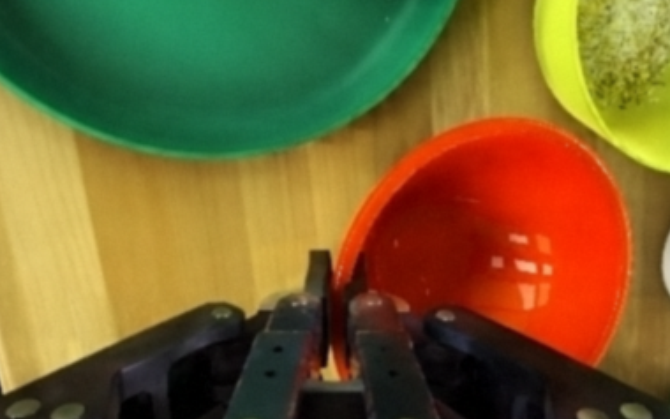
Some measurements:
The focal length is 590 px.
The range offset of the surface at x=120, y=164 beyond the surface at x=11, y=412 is 4 inches.
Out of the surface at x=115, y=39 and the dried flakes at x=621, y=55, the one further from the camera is the dried flakes at x=621, y=55.
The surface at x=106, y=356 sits 5 inches from the camera.
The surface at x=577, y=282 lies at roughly 9 inches from the camera.
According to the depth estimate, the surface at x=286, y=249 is 9 inches from the camera.
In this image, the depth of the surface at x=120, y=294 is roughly 9 inches.
